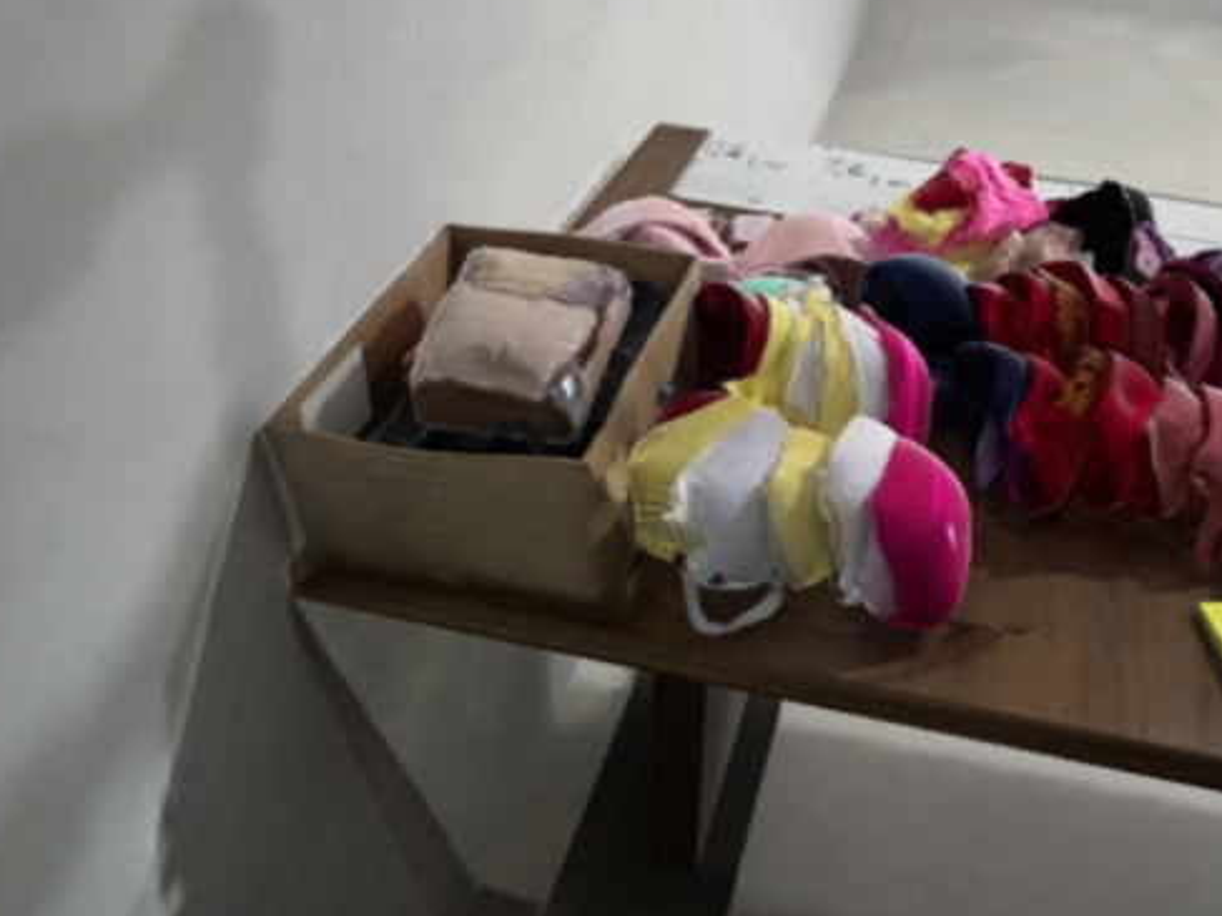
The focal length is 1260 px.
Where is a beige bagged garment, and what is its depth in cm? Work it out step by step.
Pixel: (548, 365)
Edge pixels: (424, 331), (607, 359)
Apparent span = sqrt((607 - 424)^2 + (359 - 331)^2) = 185 px
Physical span: about 13.4 cm
Distance from the camera = focal length * physical span / apparent span = 1260 * 13.4 / 185 = 91.3 cm
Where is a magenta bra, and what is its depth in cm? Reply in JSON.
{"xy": [914, 543], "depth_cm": 84.2}
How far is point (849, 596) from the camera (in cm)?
86.1
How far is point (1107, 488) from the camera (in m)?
0.963
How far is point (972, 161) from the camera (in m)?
1.248
